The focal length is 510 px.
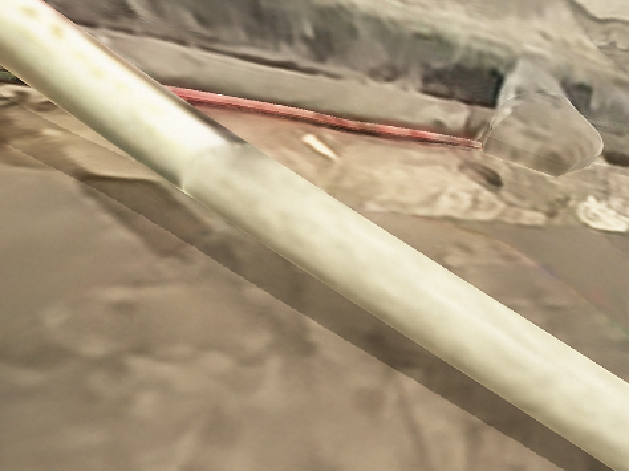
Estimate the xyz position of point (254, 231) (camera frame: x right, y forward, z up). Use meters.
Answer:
(-0.026, 0.222, 0.002)

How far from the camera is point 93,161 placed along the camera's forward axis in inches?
11.53

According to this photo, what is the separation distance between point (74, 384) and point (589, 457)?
0.233m

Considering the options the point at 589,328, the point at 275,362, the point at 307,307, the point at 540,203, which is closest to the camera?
the point at 275,362

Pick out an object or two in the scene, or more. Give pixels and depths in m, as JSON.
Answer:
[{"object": "off-white pipe", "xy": [11, 35], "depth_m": 0.222}, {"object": "thin red cable", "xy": [392, 130], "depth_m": 0.463}]

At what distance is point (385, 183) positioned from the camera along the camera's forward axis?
15.56 inches

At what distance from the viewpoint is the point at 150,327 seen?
8.62 inches

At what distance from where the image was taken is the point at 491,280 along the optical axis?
1.076ft

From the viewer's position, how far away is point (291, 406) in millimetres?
210

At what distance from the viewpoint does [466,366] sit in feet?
0.693

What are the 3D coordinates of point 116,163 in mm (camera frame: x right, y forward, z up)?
(-113, 296, 41)

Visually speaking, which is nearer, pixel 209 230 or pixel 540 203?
pixel 209 230

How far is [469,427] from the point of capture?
9.03 inches

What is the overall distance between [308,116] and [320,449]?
291 millimetres

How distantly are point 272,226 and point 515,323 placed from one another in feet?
0.363

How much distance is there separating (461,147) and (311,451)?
38.0 centimetres

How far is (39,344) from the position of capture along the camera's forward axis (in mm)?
200

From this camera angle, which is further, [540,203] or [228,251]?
[540,203]
